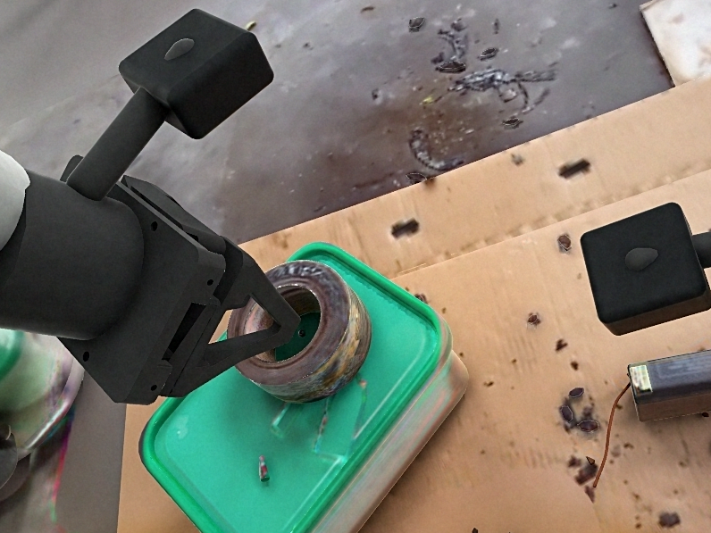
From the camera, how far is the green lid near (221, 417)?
46.4 cm.
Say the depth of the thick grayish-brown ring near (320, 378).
41.9 cm.
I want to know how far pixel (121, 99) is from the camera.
82.2 cm.
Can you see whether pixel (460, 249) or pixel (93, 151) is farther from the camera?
Pixel (460, 249).
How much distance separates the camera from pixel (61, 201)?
25.1 cm.
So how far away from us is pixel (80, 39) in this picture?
91.9 cm.
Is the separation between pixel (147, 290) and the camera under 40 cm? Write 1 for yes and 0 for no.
1
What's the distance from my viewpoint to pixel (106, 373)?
26.9 cm.
